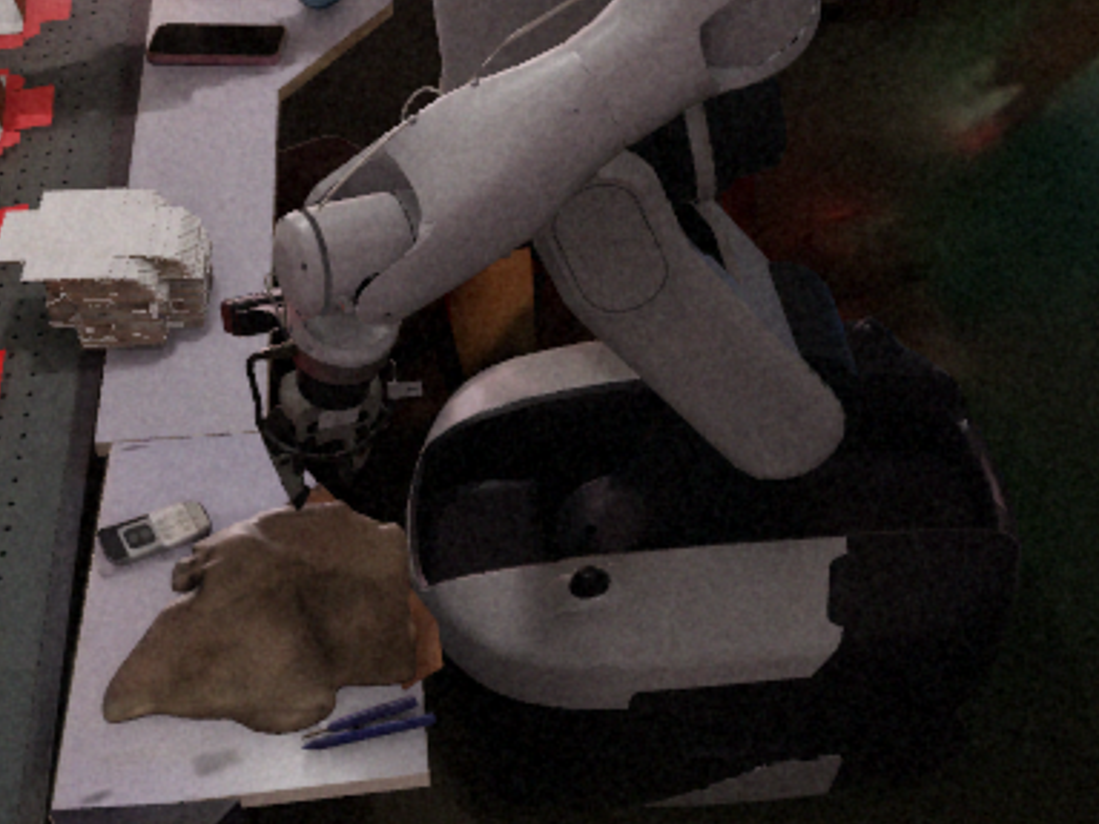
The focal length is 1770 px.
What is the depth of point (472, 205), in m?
1.167
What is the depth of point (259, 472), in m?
1.582
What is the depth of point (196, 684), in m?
1.407
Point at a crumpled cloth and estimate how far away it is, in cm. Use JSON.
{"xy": [262, 584], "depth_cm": 147.7}
